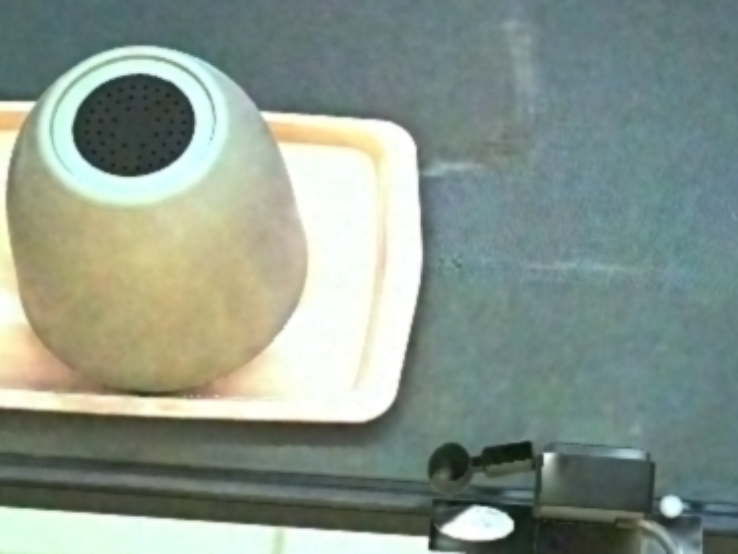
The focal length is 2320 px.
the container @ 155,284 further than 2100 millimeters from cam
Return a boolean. false
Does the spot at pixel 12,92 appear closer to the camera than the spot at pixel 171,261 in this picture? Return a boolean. false
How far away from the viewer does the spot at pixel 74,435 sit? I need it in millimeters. That's 978 millimeters.
